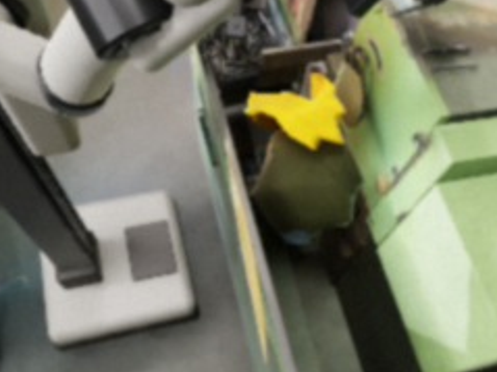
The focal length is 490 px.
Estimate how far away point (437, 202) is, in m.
0.67
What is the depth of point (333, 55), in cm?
93.1
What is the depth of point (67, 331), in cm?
154.2
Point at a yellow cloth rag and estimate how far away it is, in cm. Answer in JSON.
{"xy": [312, 127], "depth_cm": 79.4}
